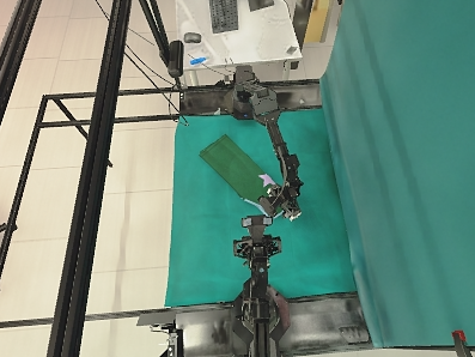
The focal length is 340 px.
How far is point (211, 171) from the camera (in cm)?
150.9
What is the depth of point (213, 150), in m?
1.550
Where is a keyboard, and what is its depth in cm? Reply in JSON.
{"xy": [229, 11], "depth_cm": 200.0}
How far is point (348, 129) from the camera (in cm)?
135.5
